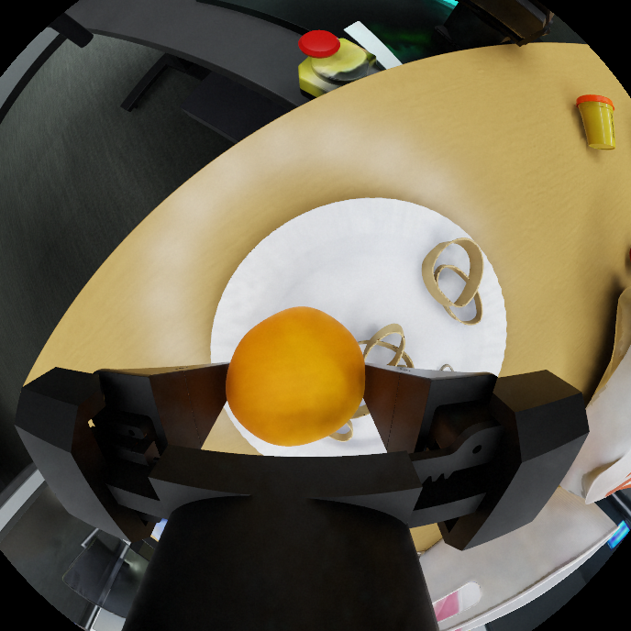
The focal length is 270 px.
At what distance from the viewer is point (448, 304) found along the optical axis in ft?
0.539

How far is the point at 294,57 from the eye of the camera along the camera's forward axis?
19.8cm

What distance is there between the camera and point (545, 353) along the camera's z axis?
0.655 ft

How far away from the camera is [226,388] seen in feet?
0.399

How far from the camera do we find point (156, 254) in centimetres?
17.2

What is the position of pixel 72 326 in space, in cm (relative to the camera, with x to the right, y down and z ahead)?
(-23.7, 1.1, 18.5)

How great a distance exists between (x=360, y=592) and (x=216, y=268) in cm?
18.6

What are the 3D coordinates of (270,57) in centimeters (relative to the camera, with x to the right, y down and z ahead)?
(-4.8, -29.0, 19.7)

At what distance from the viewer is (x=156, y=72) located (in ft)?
2.267

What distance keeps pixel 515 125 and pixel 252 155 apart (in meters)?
0.228

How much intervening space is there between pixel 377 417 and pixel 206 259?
149 millimetres

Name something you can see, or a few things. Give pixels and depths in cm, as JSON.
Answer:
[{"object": "rubber bands", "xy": [470, 284], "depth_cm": 15.6}, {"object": "rubber band", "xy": [385, 330], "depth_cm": 16.2}, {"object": "orange toy fruit", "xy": [282, 373], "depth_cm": 10.4}]

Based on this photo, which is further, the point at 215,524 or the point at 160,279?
the point at 160,279

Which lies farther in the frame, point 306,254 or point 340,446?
point 340,446

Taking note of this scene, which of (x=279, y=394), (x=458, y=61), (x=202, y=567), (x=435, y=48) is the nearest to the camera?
(x=202, y=567)

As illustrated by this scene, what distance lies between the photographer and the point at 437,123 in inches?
5.91

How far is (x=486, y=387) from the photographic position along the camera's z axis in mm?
73

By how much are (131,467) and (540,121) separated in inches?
14.47
